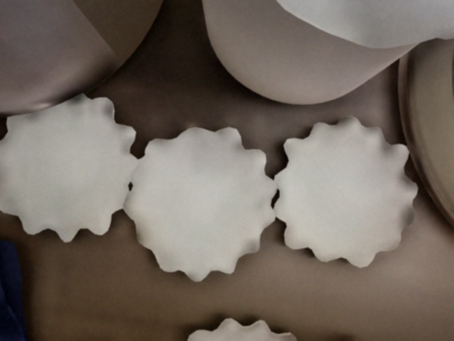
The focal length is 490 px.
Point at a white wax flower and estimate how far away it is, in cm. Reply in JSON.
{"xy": [348, 200], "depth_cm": 10.2}
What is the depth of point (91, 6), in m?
0.077
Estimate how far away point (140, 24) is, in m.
0.100
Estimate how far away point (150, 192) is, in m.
0.102
